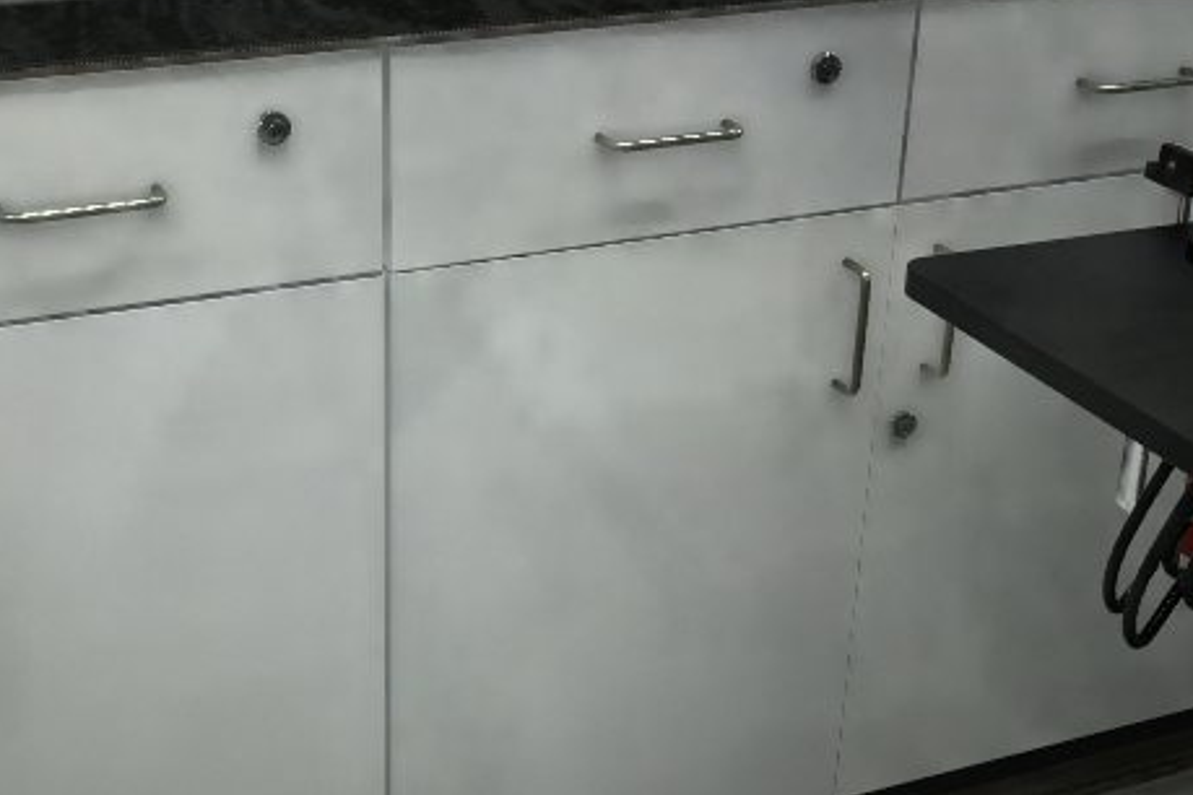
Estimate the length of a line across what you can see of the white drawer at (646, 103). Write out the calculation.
Physical size ≈ 16.0 cm
Edges: (639, 18), (659, 233)
Size in pixels = √((659 − 639)² + (233 − 18)²) = 216 px
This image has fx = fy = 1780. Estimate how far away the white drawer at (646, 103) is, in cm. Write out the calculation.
Distance from the camera = focal length × physical size ÷ size in pixels = 1780 × 16.0 ÷ 216 = 131.9 cm
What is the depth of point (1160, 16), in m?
1.385
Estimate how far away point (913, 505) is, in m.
1.469
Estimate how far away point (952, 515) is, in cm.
148.9
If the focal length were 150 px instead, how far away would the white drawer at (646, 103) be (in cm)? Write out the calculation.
Distance from the camera = focal length × physical size ÷ size in pixels = 150 × 16.0 ÷ 216 = 11.1 cm
